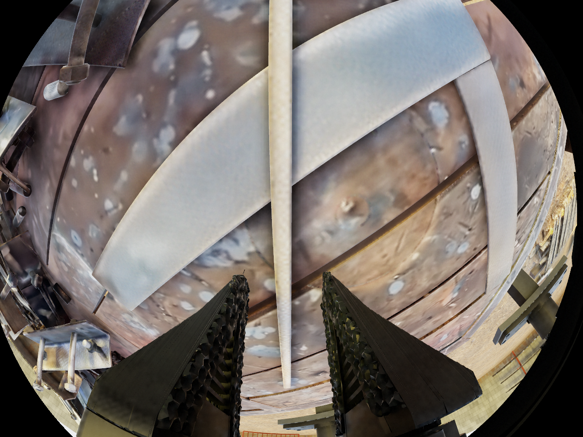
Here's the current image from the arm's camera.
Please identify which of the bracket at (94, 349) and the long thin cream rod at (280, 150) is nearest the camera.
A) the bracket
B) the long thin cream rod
B

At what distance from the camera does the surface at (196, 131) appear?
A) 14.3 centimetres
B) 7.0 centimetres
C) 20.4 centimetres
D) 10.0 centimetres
B

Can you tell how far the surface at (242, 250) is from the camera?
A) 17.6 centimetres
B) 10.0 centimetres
B

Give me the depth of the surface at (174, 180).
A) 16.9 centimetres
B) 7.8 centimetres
B

